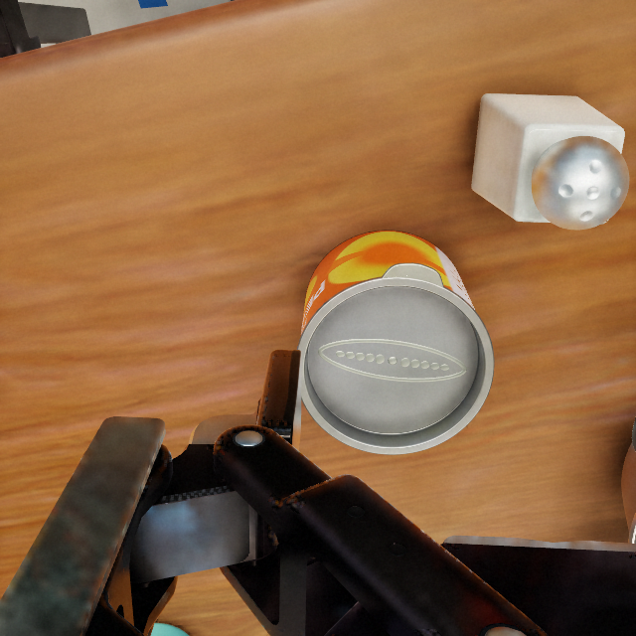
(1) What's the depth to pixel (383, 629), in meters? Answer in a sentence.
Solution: The distance from the camera to pixel (383, 629) comes out to 0.086 m.
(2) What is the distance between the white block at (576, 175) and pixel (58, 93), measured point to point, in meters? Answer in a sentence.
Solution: From the white block at (576, 175) to pixel (58, 93) it is 0.184 m.
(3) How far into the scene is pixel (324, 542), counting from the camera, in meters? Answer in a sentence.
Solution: The camera is separated from pixel (324, 542) by 0.093 m.
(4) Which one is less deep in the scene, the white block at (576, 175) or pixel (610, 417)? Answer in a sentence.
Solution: Comparing how far the white block at (576, 175) and pixel (610, 417) are from the camera, the nearer is the white block at (576, 175).
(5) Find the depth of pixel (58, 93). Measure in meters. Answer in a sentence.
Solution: The depth of pixel (58, 93) is 0.263 m.
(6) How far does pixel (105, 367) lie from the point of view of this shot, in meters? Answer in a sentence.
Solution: In this image, the depth of pixel (105, 367) is roughly 0.306 m.
